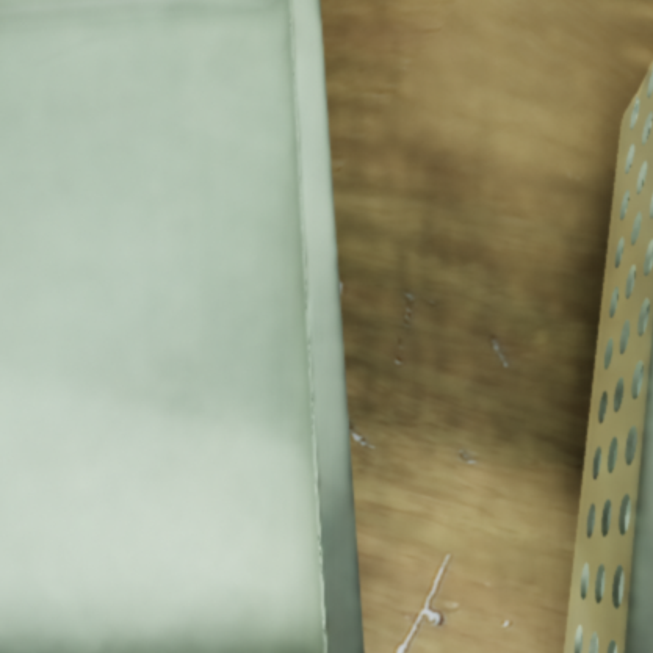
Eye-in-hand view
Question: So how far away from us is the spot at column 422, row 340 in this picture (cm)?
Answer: ~22.2 cm

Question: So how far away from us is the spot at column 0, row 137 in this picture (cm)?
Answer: ~24.4 cm

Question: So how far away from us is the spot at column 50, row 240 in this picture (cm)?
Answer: ~23.3 cm

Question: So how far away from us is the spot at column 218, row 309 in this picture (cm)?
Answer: ~22.4 cm

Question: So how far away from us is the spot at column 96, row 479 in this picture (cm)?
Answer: ~21.0 cm

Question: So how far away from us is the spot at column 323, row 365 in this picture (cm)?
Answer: ~13.3 cm

